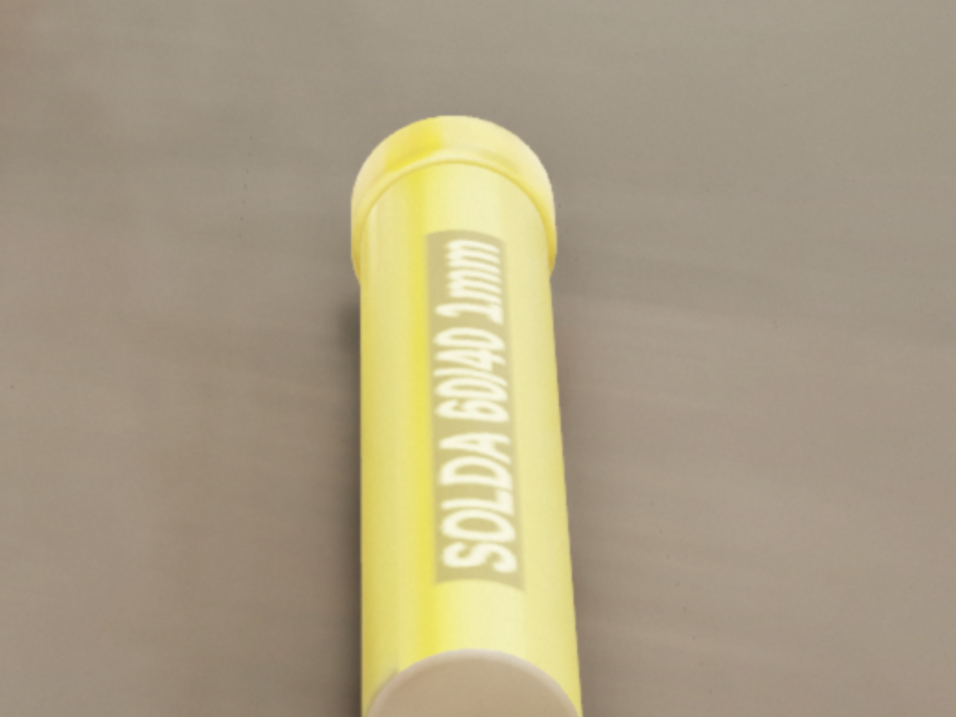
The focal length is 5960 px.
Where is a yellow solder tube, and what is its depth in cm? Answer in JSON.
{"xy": [462, 625], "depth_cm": 39.2}
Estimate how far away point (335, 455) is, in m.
0.46
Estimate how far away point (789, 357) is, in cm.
46.2
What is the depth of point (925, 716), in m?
0.41
